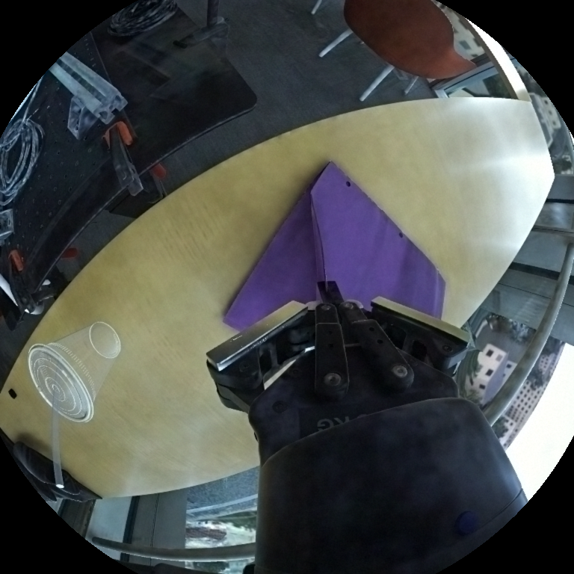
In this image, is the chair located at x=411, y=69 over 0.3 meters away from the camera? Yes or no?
Yes
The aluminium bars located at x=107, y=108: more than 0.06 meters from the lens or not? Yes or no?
Yes
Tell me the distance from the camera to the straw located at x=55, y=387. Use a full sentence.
The camera depth at the straw located at x=55, y=387 is 0.118 meters.
